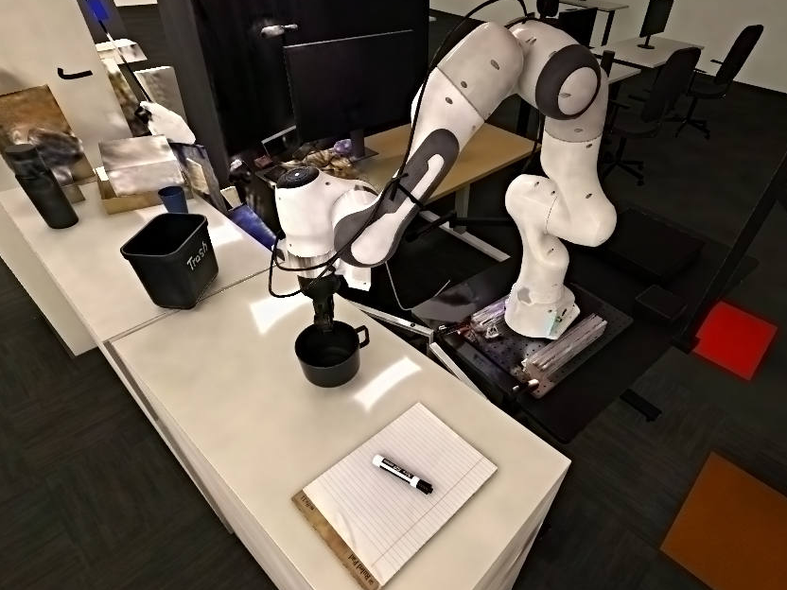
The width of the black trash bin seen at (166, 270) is 184 millimeters.
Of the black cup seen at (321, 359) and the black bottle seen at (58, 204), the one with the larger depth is the black bottle.
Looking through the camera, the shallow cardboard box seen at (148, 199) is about 1410 millimeters away.
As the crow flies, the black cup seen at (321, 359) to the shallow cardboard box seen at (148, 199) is 924 millimeters.
